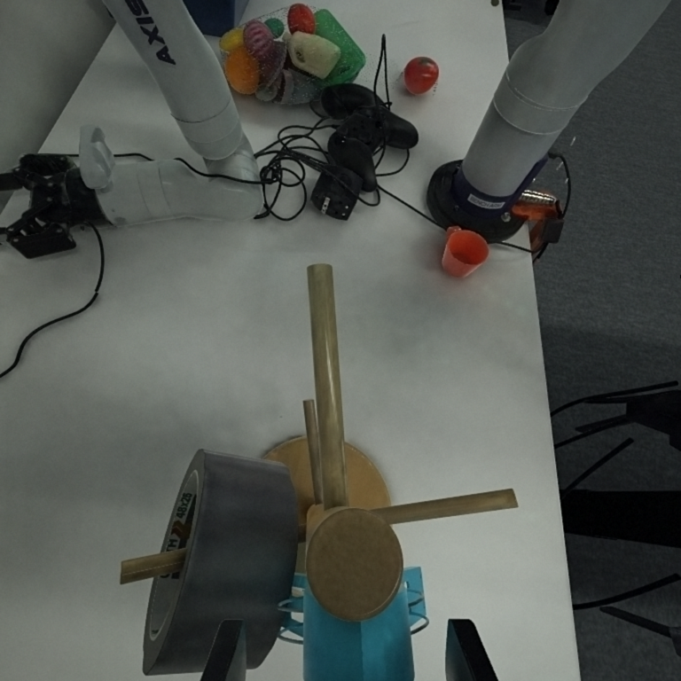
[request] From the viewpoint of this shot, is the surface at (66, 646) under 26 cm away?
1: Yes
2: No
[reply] 2: No
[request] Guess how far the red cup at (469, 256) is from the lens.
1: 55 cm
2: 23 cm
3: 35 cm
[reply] 1: 55 cm
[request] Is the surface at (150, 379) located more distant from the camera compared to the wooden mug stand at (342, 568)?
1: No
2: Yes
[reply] 2: Yes
